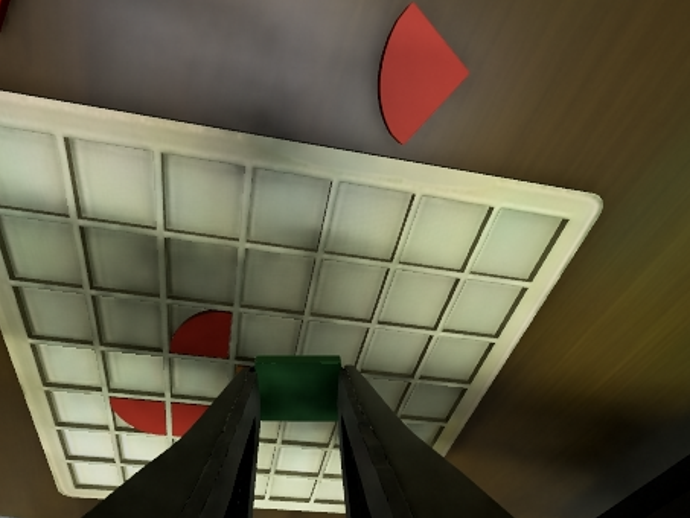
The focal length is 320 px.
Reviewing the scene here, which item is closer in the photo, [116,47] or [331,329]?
[116,47]

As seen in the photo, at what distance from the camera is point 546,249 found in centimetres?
13.8

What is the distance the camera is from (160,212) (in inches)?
3.93

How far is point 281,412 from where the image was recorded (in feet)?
0.312

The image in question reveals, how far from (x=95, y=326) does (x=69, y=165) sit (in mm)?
65

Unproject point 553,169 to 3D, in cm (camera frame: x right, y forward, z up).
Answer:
(6.9, 12.8, 3.0)

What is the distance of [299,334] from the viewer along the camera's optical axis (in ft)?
0.443

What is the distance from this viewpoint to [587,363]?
0.589ft

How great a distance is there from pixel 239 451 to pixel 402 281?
0.090 metres

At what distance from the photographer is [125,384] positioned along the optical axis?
133 millimetres

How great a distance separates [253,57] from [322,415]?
110 mm

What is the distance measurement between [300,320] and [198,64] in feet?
0.320

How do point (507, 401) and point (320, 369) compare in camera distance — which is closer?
point (320, 369)

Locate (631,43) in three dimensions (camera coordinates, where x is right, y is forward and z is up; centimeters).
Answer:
(8.1, 11.4, 6.3)

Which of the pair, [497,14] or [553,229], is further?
[553,229]

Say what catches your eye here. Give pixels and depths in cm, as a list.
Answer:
- white grid board (242, 226): 10.8 cm

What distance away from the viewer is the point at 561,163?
0.127 meters

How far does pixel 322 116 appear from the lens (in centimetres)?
10.3
